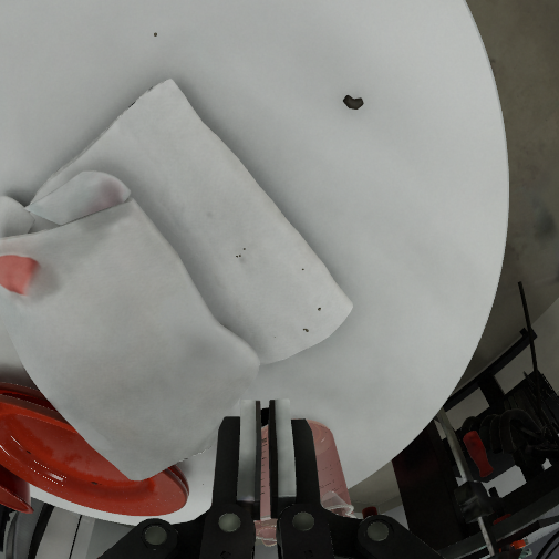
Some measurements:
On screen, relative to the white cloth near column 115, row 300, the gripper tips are lower.
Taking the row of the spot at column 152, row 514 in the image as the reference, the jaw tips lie above it.
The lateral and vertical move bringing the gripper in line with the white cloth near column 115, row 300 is 6.2 centimeters to the left and 1.9 centimeters up.
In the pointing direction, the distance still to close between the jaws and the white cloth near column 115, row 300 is 3.9 centimeters.
